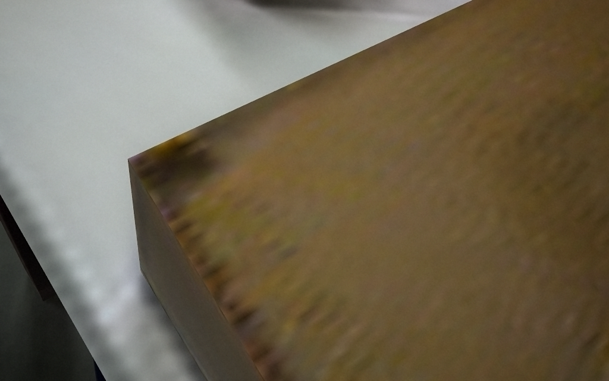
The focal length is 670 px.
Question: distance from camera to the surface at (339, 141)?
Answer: roughly 0.141 meters

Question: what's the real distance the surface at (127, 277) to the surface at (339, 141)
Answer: roughly 0.092 meters

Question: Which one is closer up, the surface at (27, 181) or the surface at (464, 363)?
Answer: the surface at (464, 363)

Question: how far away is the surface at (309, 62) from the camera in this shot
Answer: roughly 0.242 meters

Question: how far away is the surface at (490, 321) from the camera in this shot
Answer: roughly 0.132 meters

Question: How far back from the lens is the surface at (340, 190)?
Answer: roughly 0.137 meters

